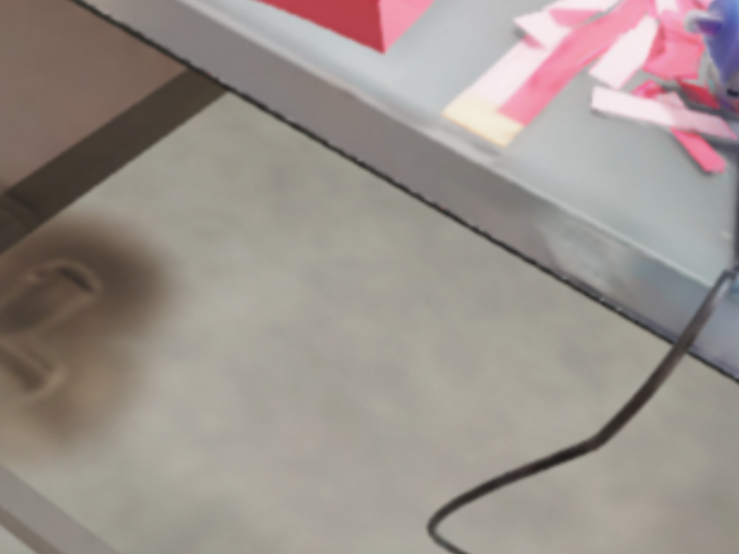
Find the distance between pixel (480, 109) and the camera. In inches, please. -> The depth is 15.8 inches.
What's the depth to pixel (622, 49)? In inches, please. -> Roughly 17.2 inches from the viewpoint.
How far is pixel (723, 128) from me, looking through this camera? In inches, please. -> Depth: 16.5 inches.
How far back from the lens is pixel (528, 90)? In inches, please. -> The camera is 16.3 inches from pixel (528, 90).
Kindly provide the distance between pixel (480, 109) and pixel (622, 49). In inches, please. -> ~2.8 inches
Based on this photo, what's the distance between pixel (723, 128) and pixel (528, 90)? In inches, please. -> That's roughly 2.7 inches.
